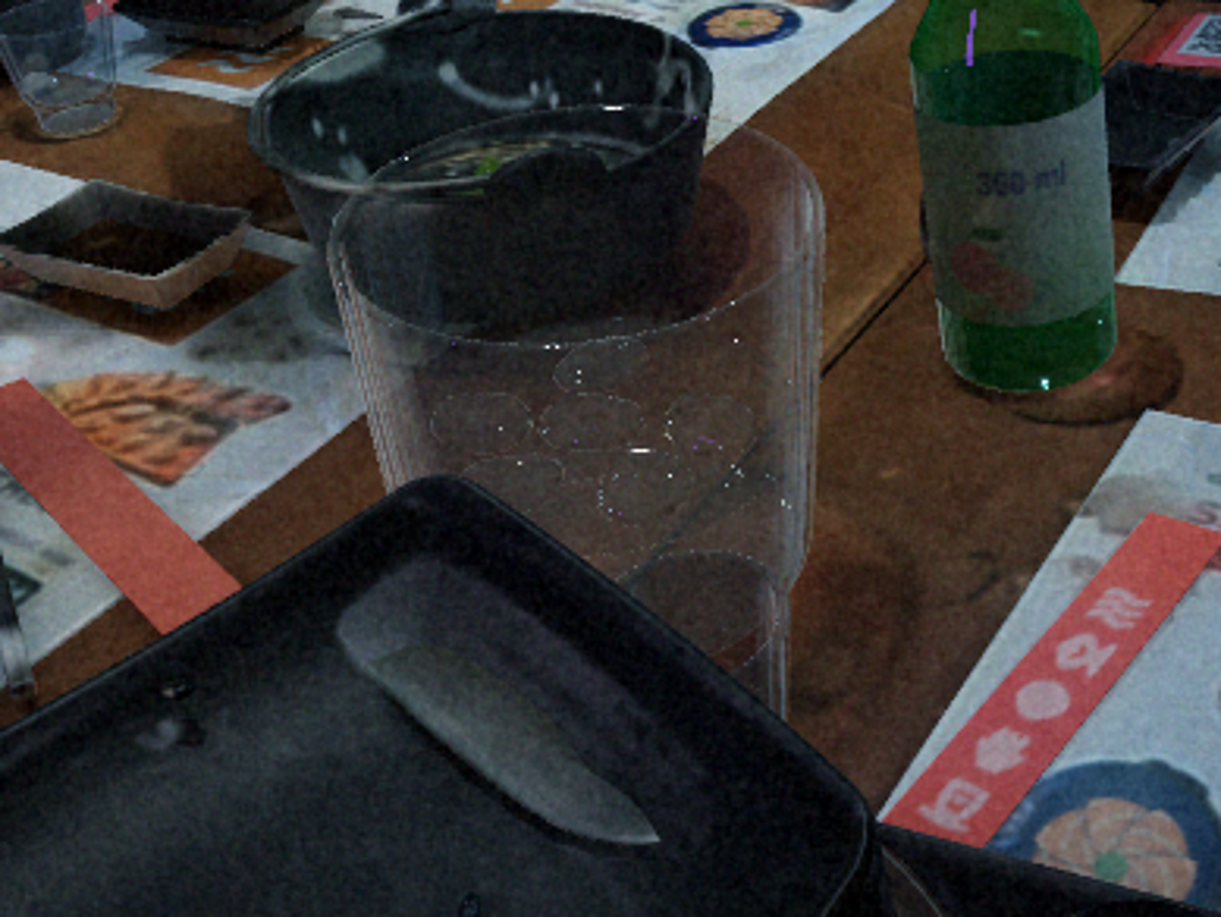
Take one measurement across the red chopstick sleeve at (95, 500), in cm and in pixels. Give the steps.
Physical size: about 2.7 cm
Opposite edges: (66, 530), (122, 474)
Size in the image = sqrt((122 - 66)^2 + (530 - 474)^2) = 79 px
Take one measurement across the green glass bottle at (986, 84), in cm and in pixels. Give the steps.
Physical size: about 6.1 cm
Opposite edges: (913, 91), (1101, 73)
Size in the image = sqrt((1101 - 913)^2 + (91 - 73)^2) = 189 px
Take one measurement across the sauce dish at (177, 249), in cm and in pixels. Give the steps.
Physical size: about 8.7 cm
Opposite edges: (25, 221), (228, 264)
Size in the image = sqrt((228 - 25)^2 + (264 - 221)^2) = 208 px
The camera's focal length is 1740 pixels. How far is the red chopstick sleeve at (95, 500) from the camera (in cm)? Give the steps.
Depth = focal length * physical size / size in the image = 1740 * 2.7 / 79 = 59.5 cm
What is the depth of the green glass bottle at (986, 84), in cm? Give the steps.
Depth = focal length * physical size / size in the image = 1740 * 6.1 / 189 = 56.2 cm
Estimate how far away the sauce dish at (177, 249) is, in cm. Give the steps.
Depth = focal length * physical size / size in the image = 1740 * 8.7 / 208 = 72.8 cm
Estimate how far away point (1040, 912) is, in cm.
39.1
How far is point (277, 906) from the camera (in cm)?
30.6
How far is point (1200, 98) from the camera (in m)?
0.766
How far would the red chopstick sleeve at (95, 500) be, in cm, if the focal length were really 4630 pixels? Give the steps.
Depth = focal length * physical size / size in the image = 4630 * 2.7 / 79 = 158.2 cm
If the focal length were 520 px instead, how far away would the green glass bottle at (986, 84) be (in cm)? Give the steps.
Depth = focal length * physical size / size in the image = 520 * 6.1 / 189 = 16.8 cm
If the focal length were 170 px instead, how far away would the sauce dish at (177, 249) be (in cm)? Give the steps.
Depth = focal length * physical size / size in the image = 170 * 8.7 / 208 = 7.1 cm
